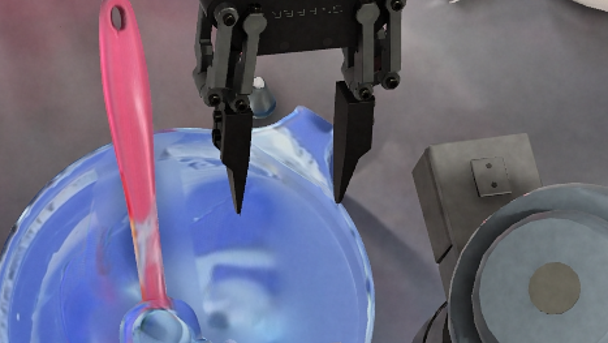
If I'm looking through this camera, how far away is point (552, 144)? ~1.86 m
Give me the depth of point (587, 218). ~1.20 m
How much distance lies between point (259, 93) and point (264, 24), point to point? ~0.36 m
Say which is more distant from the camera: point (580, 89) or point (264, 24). point (580, 89)
